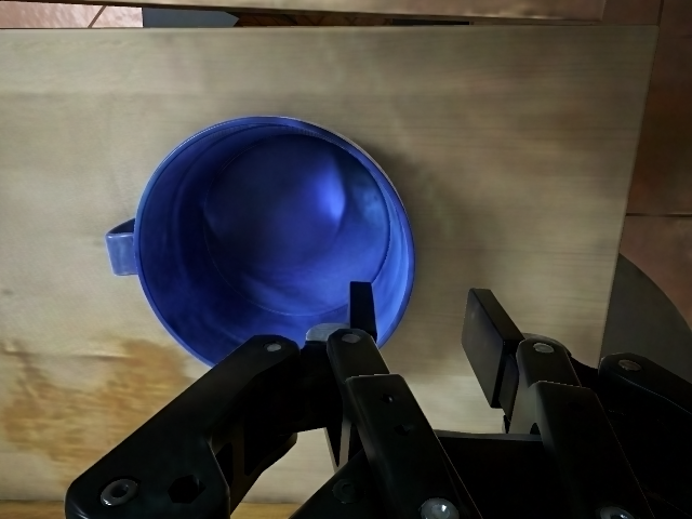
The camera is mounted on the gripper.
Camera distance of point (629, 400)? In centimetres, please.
Approx. 11.7 centimeters
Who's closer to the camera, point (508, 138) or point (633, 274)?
Point (508, 138)
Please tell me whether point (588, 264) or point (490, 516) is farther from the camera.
Point (588, 264)
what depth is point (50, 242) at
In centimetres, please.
Approx. 25.0 centimeters
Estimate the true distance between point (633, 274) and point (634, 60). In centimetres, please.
Approx. 38.8 centimeters
